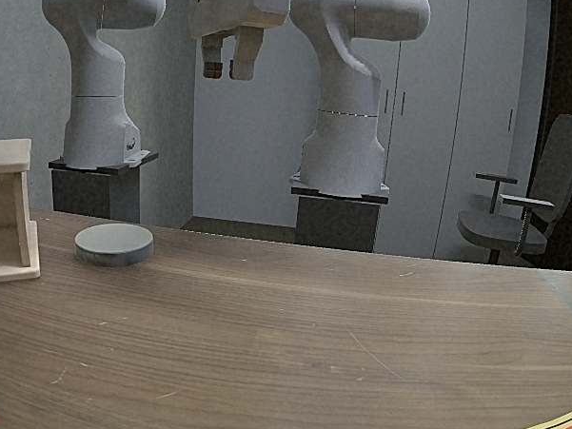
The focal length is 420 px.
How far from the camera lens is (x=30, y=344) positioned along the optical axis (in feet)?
0.849

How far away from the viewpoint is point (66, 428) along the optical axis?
0.195m

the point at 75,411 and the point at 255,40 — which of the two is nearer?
the point at 75,411

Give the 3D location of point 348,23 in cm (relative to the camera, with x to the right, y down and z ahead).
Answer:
(10.5, -32.2, 66.1)

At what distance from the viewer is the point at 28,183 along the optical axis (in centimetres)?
126.8

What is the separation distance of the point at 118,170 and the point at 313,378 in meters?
0.624

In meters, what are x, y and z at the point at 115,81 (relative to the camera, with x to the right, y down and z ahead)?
(-0.332, -0.257, 0.753)

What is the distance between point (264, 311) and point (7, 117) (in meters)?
1.213

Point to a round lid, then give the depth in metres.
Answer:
[129,247], 0.406 metres

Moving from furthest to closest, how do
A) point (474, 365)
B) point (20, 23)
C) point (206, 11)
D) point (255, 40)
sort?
point (20, 23) → point (206, 11) → point (255, 40) → point (474, 365)

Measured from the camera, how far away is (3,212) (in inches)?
16.77

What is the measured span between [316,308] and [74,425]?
22.1 cm

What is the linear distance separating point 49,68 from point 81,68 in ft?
2.529

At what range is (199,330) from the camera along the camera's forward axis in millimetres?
312

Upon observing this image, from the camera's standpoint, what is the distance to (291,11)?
2.246ft

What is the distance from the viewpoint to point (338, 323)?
33.9cm

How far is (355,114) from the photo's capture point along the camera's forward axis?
27.29 inches

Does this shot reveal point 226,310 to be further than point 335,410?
Yes
